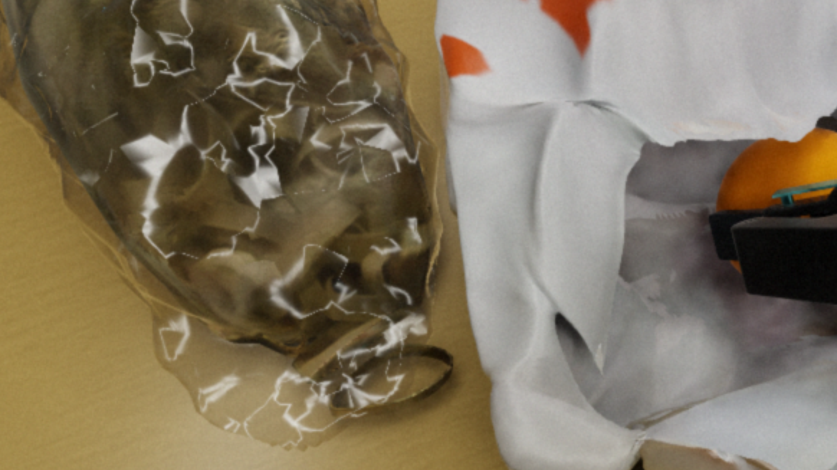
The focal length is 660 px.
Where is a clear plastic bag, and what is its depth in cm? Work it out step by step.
Pixel: (252, 227)
Endpoints: (88, 238), (411, 99)
Size in pixels = √((411 - 88)² + (238 - 99)²) = 352 px
Actual size ≈ 14.5 cm
Distance = focal length · actual size / size in pixels = 660 · 14.5 / 352 = 27.2 cm
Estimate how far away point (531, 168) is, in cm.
22.6
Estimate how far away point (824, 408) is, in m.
0.226
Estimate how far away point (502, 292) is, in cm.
21.9
